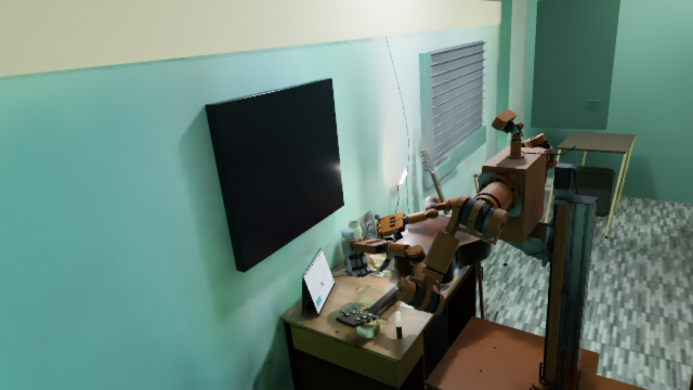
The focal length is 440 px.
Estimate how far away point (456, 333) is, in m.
2.65
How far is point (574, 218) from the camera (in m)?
1.65
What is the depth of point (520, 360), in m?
2.10
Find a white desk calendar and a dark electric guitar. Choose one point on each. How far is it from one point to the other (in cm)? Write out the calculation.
White desk calendar: at (324, 282), depth ≈ 208.7 cm
Dark electric guitar: at (440, 192), depth ≈ 301.0 cm
Offset across the image ≈ 85.4 cm
Depth offset = 301.0 − 208.7 = 92.3 cm
Straight-line distance = √(offset across the image² + depth offset²) = √(85.4² + 92.3²) = 125.7 cm
